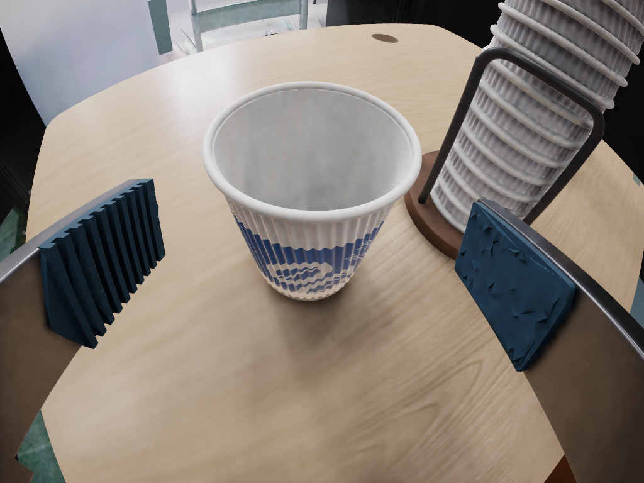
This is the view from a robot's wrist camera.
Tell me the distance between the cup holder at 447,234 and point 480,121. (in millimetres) Somewhere around 76 millimetres.
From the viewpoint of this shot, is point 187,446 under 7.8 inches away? Yes
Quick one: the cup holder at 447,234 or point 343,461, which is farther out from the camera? That would be the cup holder at 447,234.
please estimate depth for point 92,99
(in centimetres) Around 28.4 centimetres.
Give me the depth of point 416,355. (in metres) 0.148 metres or so.
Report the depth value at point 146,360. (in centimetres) Maybe 13.4 centimetres.
